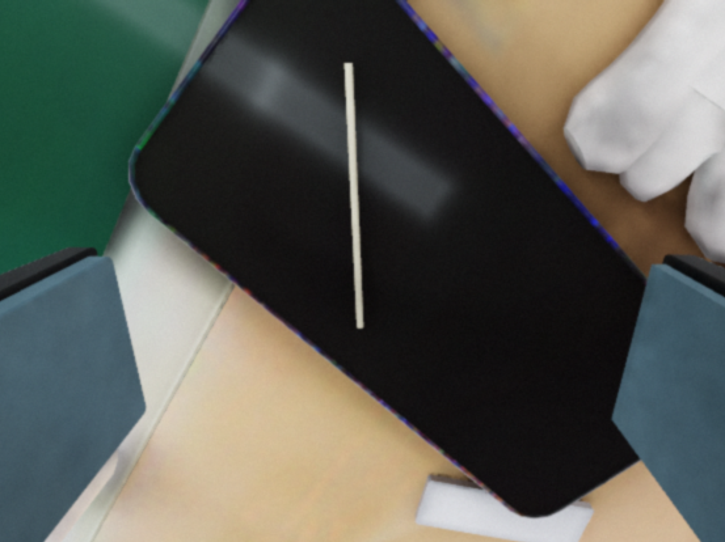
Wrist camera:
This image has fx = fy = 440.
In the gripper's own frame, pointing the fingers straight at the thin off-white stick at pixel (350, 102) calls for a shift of 0.6 centimeters to the left and 3.6 centimeters up.
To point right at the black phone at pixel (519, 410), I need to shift 4.0 centimeters to the right and 4.5 centimeters down.
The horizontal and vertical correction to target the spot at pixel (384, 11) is 0.1 centimeters to the right and 5.3 centimeters up.
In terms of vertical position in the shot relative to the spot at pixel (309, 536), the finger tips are further up.
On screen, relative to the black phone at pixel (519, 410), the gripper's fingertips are higher.
